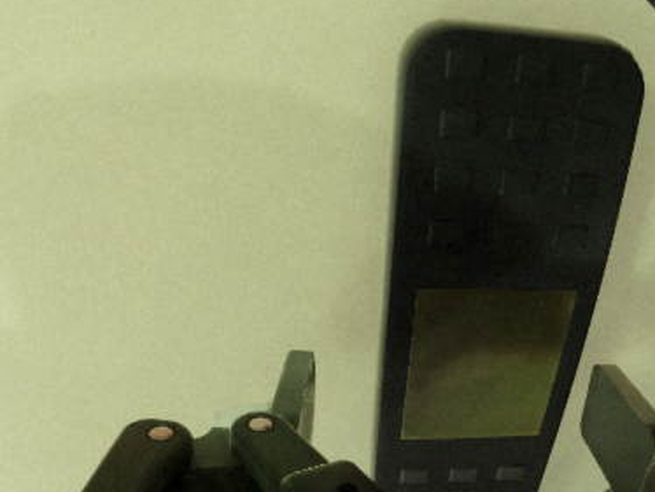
- What distance is the long black remote control at pixel column 480, row 177 from the camera at (inches)? Digits only.
= 5
- What distance is the surface at column 310, row 473 from the camera at (inches)? Digits only.
= 4
- What distance is the surface at column 239, row 161 from the camera at (inches)? Digits only.
= 6
- What distance is the surface at column 67, row 69 from the camera at (inches)? Digits only.
= 5
- What distance is the surface at column 594, row 373 from the camera at (inches)? Digits only.
= 6
